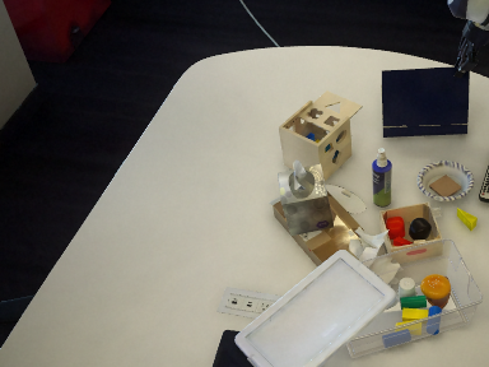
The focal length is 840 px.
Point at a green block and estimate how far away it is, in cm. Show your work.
Location: (420, 303)
Opposite edges: (400, 303), (426, 301)
Apparent span = √((426 − 400)² + (303 − 301)²) = 26 px
Actual span ≈ 6.2 cm
Distance from the camera = focal length × actual span / apparent span = 840 × 6.2 / 26 = 200.3 cm
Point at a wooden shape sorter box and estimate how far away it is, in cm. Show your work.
Location: (293, 144)
Opposite edges: (284, 121), (351, 144)
Apparent span = √((351 − 284)² + (144 − 121)²) = 71 px
Actual span ≈ 19.8 cm
Distance from the camera = focal length × actual span / apparent span = 840 × 19.8 / 71 = 234.3 cm
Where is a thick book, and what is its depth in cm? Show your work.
Location: (414, 93)
Opposite edges: (382, 103), (468, 100)
Apparent span = √((468 − 382)² + (103 − 100)²) = 86 px
Actual span ≈ 24.0 cm
Distance from the camera = focal length × actual span / apparent span = 840 × 24.0 / 86 = 234.4 cm
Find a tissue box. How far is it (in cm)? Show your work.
Location: (313, 201)
Opposite edges: (281, 204), (328, 195)
Apparent span = √((328 − 281)² + (204 − 195)²) = 48 px
Actual span ≈ 11.5 cm
Distance from the camera = focal length × actual span / apparent span = 840 × 11.5 / 48 = 201.2 cm
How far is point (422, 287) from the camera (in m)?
2.003
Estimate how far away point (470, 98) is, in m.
2.515
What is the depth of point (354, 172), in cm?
233.0
